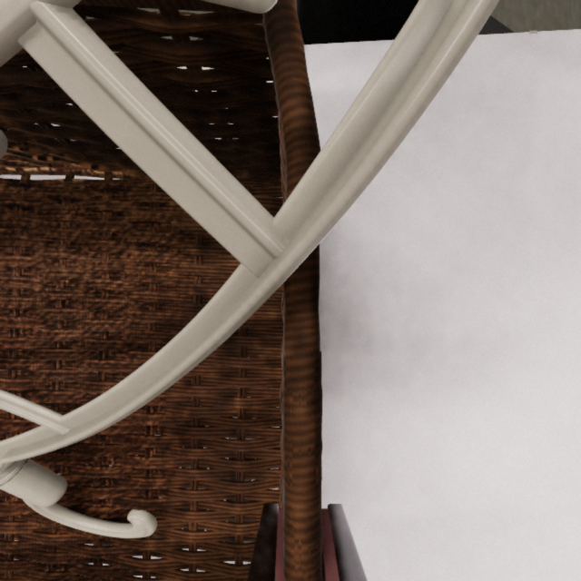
Measure how much further back the surface at (370, 475) is relative to the plastic clothes hanger located at (145, 127).
Options: 8cm | 4cm | 18cm
18cm
Give me the depth of the surface at (208, 42).
Options: 38cm | 19cm | 9cm
9cm
What depth does the camera see the surface at (436, 421) at?
Options: 24cm | 12cm
24cm
Say the depth of the surface at (507, 494).
Options: 23cm | 7cm | 13cm | 4cm
23cm
Which is closer to the camera if you compare the surface at (354, 61) and the surface at (16, 133)?
Options: the surface at (354, 61) | the surface at (16, 133)
the surface at (16, 133)
How far is the plastic clothes hanger located at (145, 127) located from the surface at (507, 494)?
Options: 30cm | 19cm | 48cm | 77cm
30cm
distance the surface at (436, 421) and the surface at (208, 42)
Options: 25cm | 13cm
25cm
